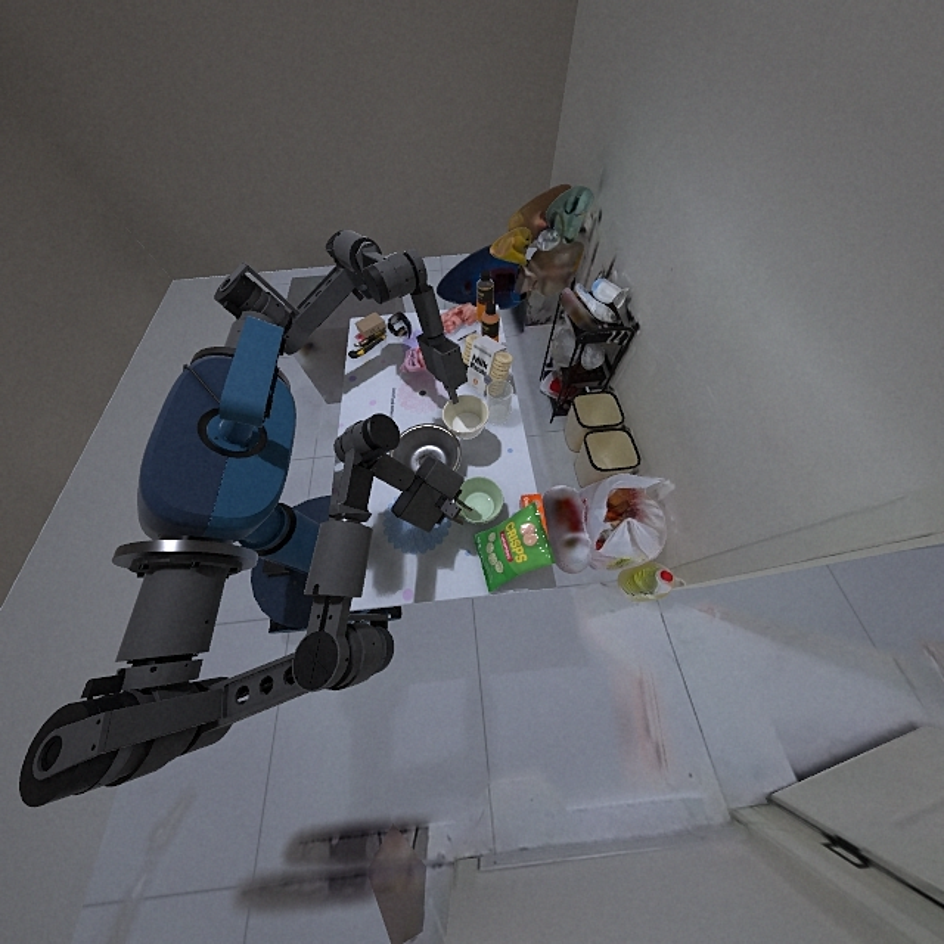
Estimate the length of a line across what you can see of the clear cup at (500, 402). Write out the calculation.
Actual size: about 12.1 cm
Edges: (500, 380), (500, 424)
Size in pixels = 424 - 380 = 44 px
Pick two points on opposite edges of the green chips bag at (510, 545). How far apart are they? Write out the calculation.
Actual size: about 11.6 cm
Edges: (501, 523), (523, 573)
Size in pixels = sqrt((523 - 501)^2 + (573 - 523)^2) = 55 px
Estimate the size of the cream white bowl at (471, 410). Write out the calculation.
Actual size: about 11.1 cm
Edges: (451, 430), (482, 399)
Size in pixels = sqrt((482 - 451)^2 + (430 - 399)^2) = 44 px
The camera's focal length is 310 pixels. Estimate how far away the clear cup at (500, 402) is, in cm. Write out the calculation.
Distance = focal length * actual size / size in pixels = 310 * 12.1 / 44 = 85.2 cm
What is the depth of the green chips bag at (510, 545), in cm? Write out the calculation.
Distance = focal length * actual size / size in pixels = 310 * 11.6 / 55 = 65.4 cm
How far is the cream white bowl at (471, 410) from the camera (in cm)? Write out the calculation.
Distance = focal length * actual size / size in pixels = 310 * 11.1 / 44 = 78.2 cm
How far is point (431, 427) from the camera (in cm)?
85.0
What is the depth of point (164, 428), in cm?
44.1
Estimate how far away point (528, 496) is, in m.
0.763
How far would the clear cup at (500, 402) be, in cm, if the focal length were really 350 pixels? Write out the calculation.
Distance = focal length * actual size / size in pixels = 350 * 12.1 / 44 = 96.2 cm
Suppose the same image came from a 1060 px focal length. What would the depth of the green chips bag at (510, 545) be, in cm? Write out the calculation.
Distance = focal length * actual size / size in pixels = 1060 * 11.6 / 55 = 223.6 cm
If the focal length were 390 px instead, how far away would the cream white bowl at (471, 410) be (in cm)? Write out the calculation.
Distance = focal length * actual size / size in pixels = 390 * 11.1 / 44 = 98.4 cm
